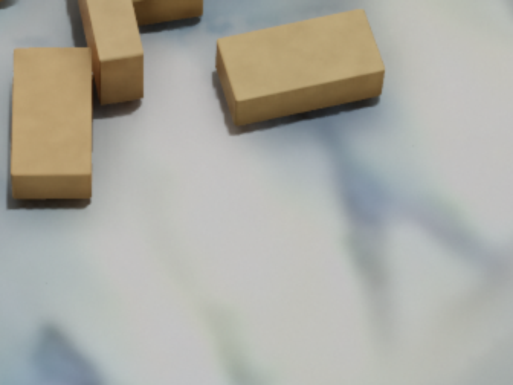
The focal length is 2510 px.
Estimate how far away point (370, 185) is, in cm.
32.0
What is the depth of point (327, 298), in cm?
31.3
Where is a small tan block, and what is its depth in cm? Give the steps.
Pixel: (49, 95)
Endpoints: (51, 47), (51, 198)
Apparent size = 198 - 47 = 151 px
Actual size: about 2.0 cm
Distance = focal length * actual size / apparent size = 2510 * 2.0 / 151 = 33.2 cm
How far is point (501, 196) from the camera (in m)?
0.32
